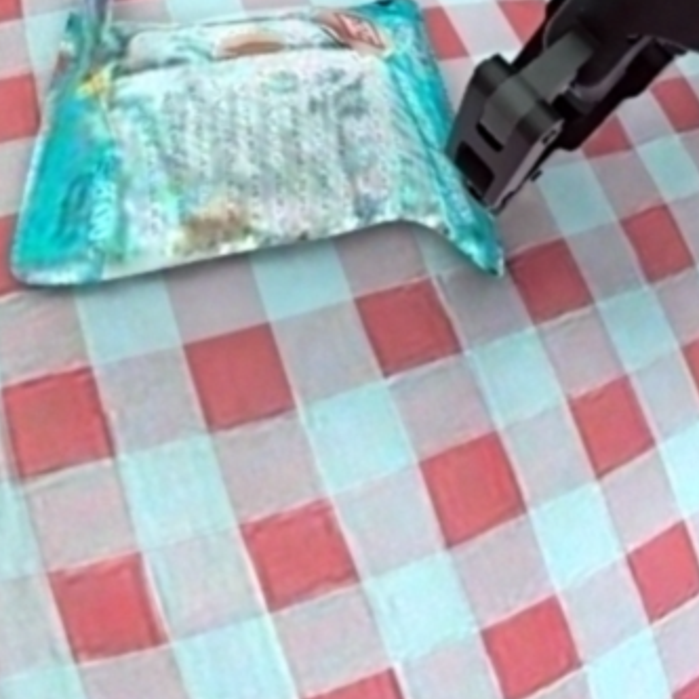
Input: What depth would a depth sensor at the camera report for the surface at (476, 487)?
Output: about 31.3cm
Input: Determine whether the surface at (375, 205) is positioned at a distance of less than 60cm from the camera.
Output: yes
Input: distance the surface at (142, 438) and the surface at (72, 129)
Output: about 14.5cm
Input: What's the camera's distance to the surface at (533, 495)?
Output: about 31.8cm
